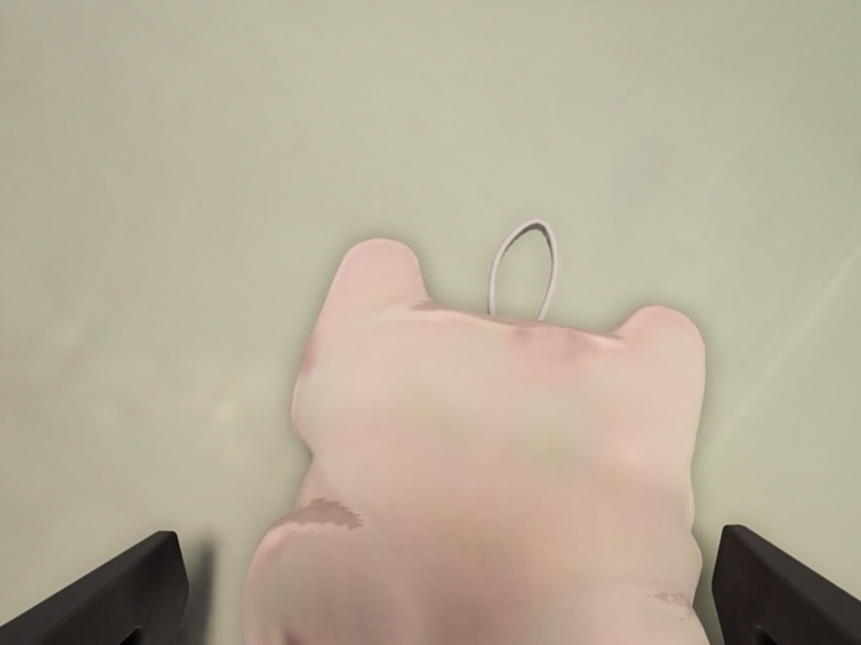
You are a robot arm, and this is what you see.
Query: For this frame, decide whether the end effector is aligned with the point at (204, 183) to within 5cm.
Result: No
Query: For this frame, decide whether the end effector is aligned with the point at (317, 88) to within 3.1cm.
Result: No
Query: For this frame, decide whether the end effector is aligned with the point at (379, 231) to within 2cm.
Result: No
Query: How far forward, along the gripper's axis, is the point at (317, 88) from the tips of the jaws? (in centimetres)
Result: Roughly 6.7cm
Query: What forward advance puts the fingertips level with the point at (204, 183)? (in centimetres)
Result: Roughly 5.5cm
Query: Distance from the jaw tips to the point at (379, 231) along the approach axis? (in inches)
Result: Roughly 1.9in
